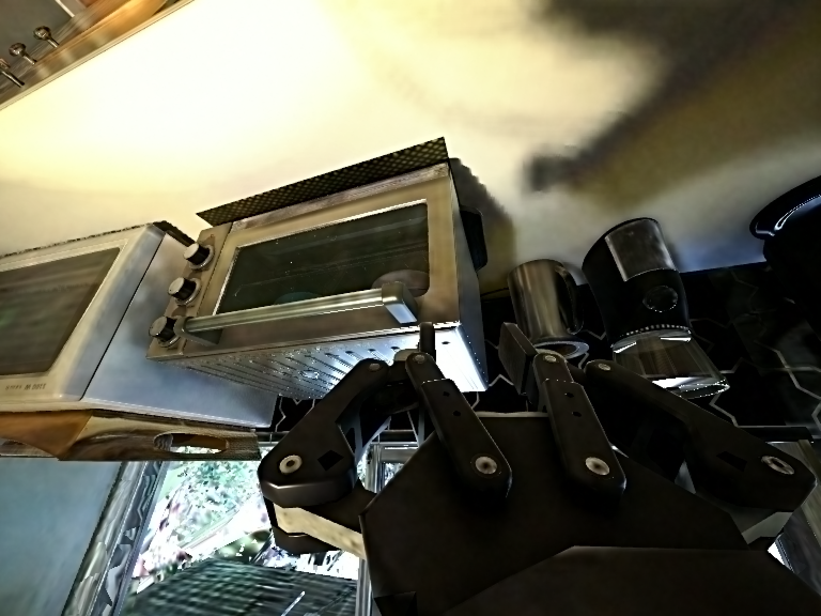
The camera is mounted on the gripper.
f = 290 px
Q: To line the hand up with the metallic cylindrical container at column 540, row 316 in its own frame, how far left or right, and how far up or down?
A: 0.215 m right, then 0.134 m down.
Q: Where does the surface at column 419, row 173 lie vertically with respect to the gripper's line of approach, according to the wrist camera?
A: 0.104 m up.
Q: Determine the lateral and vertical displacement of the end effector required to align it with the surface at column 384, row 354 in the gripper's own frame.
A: 0.061 m left, then 0.099 m down.
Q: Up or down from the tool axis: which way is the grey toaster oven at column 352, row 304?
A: Down.
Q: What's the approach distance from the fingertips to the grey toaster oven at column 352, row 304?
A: 0.096 m.
